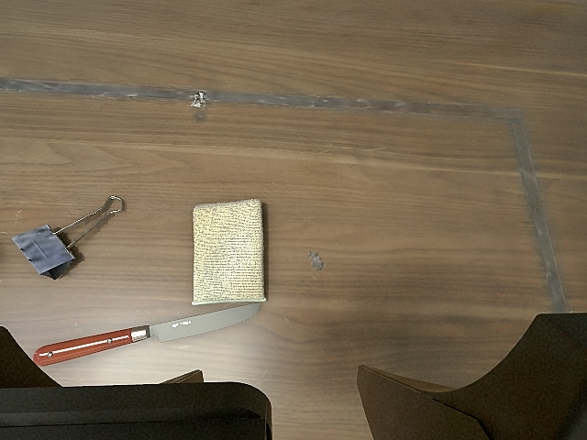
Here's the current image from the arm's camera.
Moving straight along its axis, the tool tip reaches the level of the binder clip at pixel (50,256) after 0.169 m.
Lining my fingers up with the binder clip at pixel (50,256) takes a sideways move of 0.228 m left.
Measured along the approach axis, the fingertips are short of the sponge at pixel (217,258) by 0.169 m.
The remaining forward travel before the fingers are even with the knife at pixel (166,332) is 0.133 m.
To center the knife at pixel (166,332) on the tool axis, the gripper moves 0.114 m left and 0.094 m down.
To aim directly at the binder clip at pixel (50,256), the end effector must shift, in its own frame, down.
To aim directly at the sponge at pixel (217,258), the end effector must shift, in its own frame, down.
